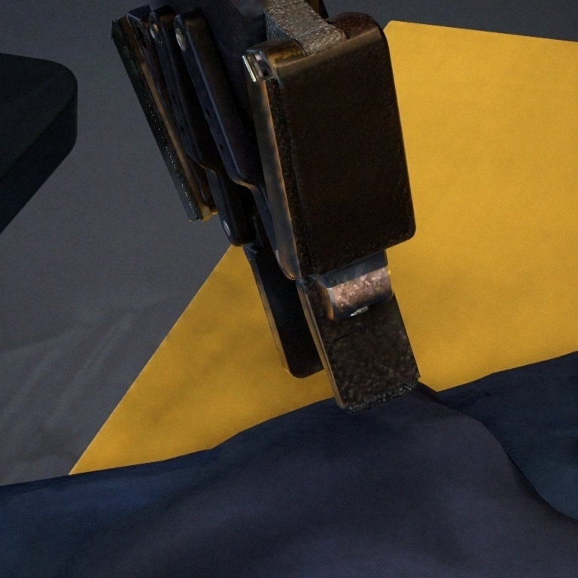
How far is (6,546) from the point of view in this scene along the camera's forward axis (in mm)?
508

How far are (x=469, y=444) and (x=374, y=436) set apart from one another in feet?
0.082

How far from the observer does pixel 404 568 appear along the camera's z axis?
1.553 ft

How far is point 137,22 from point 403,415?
126 millimetres

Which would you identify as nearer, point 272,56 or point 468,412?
point 272,56

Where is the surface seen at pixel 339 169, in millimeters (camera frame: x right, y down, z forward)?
(11, -26, 442)

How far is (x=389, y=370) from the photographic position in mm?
495

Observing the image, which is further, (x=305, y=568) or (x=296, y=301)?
(x=296, y=301)

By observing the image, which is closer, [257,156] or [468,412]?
[257,156]

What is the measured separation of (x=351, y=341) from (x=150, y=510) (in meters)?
0.069

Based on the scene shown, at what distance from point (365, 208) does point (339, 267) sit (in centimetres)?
1.6

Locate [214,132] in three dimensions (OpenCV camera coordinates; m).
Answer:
(-0.018, -0.037, 0.477)

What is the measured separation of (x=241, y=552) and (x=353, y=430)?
5.2cm

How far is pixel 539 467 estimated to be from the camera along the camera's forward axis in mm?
506

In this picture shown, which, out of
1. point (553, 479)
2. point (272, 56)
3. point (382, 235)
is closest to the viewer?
point (272, 56)

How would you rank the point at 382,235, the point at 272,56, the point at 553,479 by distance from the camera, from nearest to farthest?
the point at 272,56 < the point at 382,235 < the point at 553,479

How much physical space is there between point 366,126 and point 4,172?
0.791 feet

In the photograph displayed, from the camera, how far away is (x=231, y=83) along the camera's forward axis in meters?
0.471

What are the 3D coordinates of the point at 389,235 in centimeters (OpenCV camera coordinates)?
(2.3, -1.2, 45.9)

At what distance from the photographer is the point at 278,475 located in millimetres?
507

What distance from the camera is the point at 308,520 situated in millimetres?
491

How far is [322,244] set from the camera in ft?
1.482

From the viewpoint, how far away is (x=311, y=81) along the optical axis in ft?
1.399
